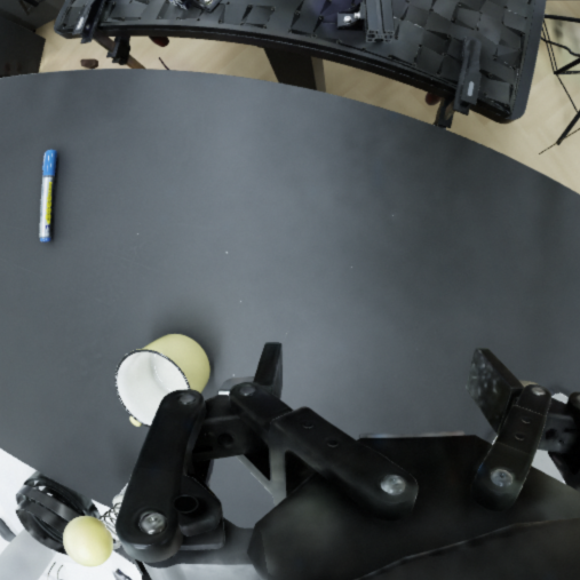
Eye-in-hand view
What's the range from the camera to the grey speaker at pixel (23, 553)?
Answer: In this image, the depth of the grey speaker at pixel (23, 553) is roughly 20.3 inches.
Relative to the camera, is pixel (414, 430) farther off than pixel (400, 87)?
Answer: No
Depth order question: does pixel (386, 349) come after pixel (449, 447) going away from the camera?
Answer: Yes
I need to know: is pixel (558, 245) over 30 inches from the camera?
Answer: No
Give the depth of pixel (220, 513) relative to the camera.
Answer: The z-distance from the camera to pixel (220, 513) is 2.6 inches.
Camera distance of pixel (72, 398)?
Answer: The camera sees pixel (72, 398) at a depth of 19.4 inches.
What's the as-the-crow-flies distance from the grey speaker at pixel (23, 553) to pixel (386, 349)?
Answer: Measured in 3D, the distance from the grey speaker at pixel (23, 553) to pixel (386, 349) is 34.4 inches.
